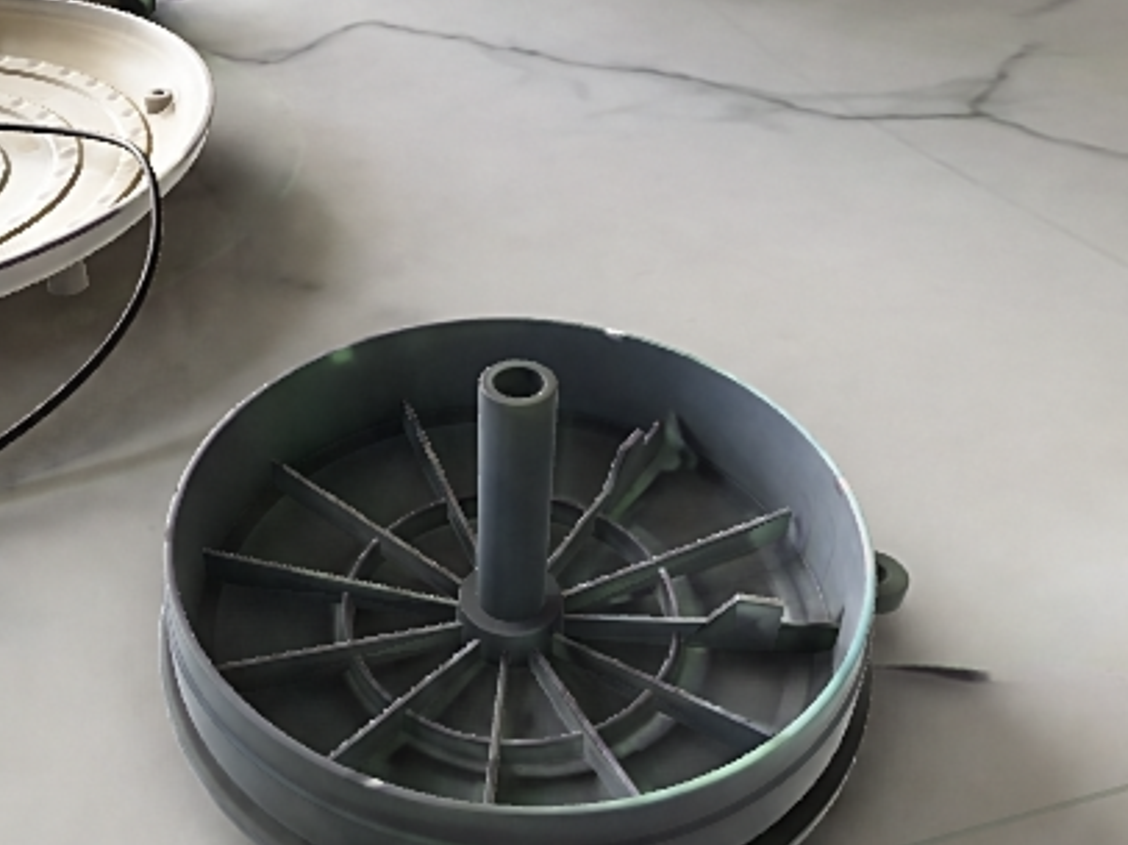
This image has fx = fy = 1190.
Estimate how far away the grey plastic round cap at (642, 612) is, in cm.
18.9
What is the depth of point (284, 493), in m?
0.22
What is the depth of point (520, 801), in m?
0.17
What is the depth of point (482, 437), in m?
0.17
